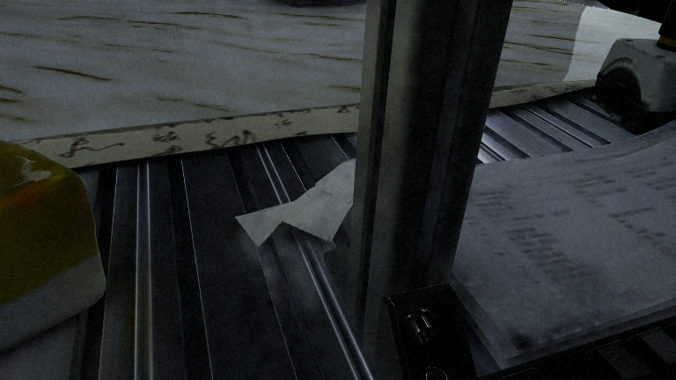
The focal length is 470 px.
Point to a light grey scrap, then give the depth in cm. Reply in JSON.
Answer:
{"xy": [314, 215], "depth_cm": 23.3}

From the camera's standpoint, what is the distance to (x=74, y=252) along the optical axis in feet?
0.625

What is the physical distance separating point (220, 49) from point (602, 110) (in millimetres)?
395

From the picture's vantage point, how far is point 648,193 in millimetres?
290

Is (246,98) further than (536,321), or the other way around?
(246,98)

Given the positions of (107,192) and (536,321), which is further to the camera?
(107,192)

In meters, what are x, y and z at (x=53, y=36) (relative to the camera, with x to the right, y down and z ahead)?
(-0.330, -0.178, 0.545)

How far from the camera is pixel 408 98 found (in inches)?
5.01

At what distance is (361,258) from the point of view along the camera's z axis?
18.0cm

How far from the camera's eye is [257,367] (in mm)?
181

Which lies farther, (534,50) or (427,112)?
(534,50)

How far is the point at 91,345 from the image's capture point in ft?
0.651

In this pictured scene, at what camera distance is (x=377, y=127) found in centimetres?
15.7

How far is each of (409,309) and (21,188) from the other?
14.9 centimetres

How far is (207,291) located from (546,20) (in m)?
0.704

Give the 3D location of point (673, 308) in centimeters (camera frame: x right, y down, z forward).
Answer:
(15.3, 5.4, 21.5)

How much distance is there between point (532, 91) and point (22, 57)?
1.638 ft

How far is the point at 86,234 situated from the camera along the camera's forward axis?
0.192 m
